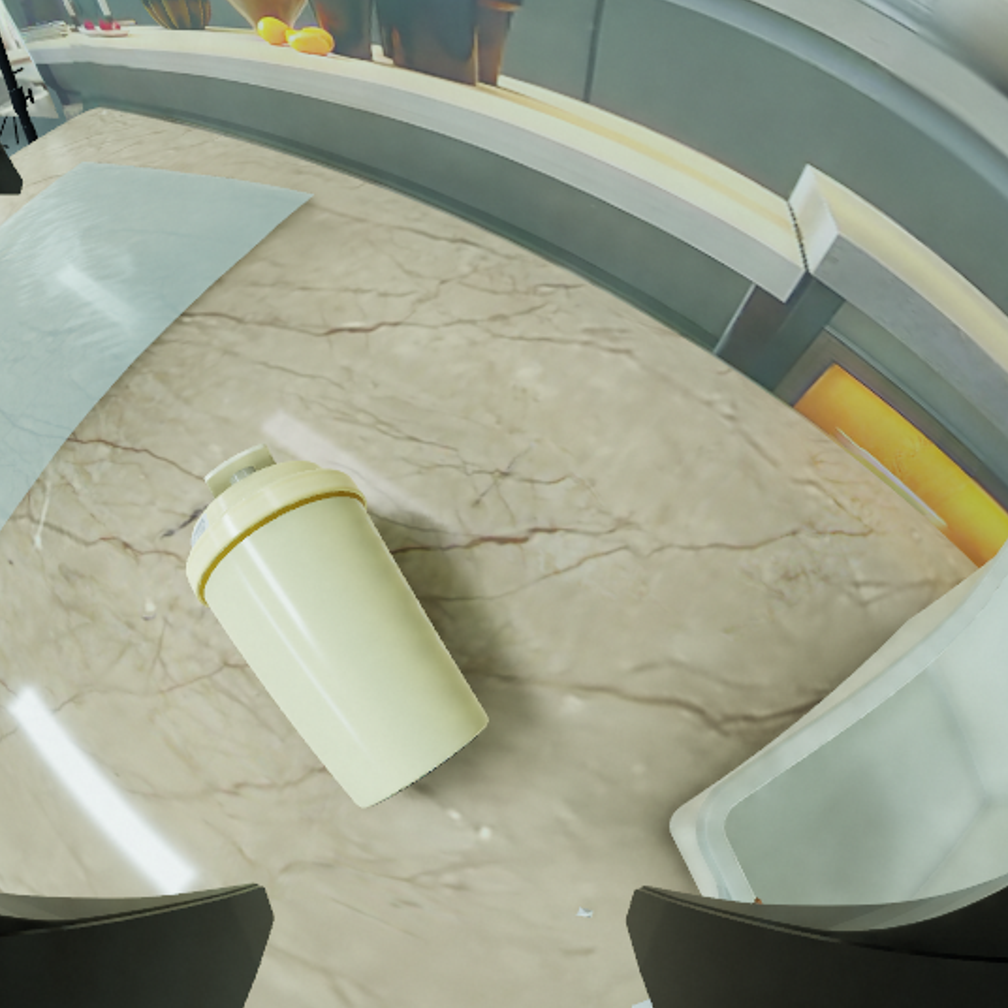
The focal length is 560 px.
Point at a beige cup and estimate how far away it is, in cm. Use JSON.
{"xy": [348, 647], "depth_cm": 20.0}
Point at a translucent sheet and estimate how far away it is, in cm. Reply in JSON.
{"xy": [36, 292], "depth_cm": 38.4}
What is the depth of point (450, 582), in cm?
29.5
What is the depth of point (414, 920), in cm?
21.7
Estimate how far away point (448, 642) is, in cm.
28.0
